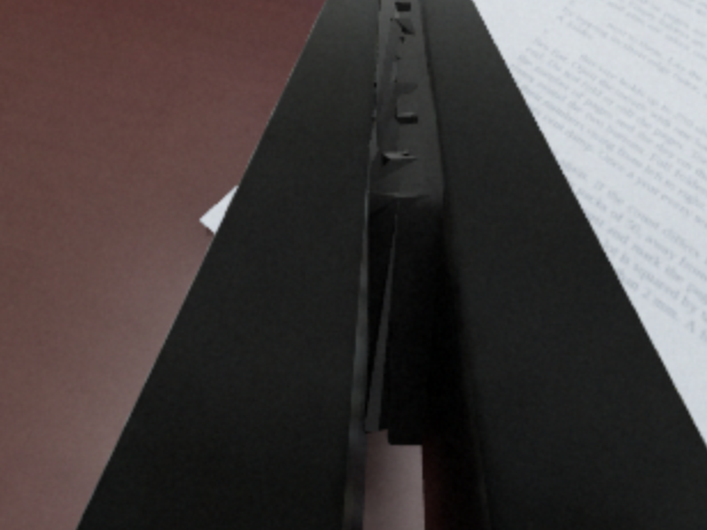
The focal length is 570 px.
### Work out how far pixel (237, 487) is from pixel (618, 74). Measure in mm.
154 mm

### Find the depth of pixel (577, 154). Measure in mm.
133 mm

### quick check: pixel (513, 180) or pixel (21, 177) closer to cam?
pixel (513, 180)

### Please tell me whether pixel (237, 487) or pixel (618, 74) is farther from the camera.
pixel (618, 74)

